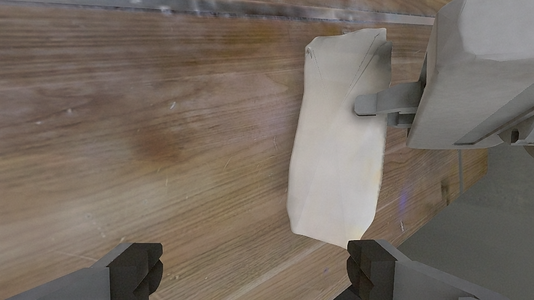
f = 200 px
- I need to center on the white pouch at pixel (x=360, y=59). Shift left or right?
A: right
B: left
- A: right
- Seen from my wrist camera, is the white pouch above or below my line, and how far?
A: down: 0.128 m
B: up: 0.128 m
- B: up: 0.128 m
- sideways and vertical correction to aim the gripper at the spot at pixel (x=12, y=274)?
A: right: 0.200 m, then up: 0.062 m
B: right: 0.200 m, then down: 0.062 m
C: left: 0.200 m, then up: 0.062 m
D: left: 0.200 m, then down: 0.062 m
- D: left: 0.200 m, then down: 0.062 m
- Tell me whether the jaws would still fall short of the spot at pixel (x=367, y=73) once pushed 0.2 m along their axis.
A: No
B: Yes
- A: No
